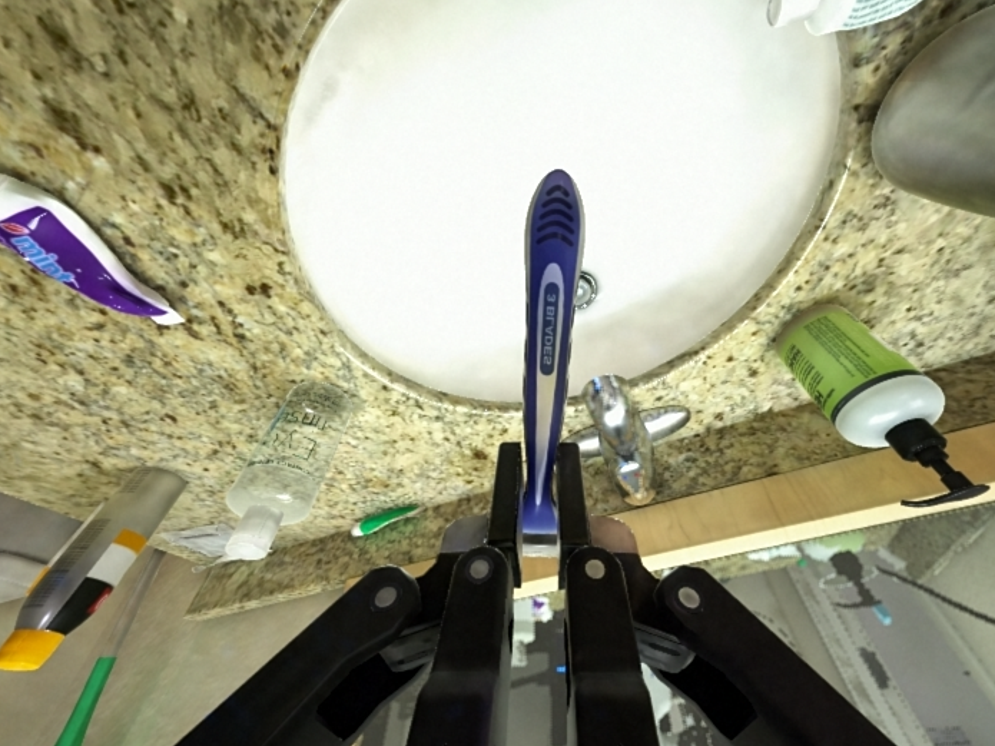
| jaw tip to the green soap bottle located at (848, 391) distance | 11.4 in |
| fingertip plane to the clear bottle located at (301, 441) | 5.8 in |
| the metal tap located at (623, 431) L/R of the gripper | Right |
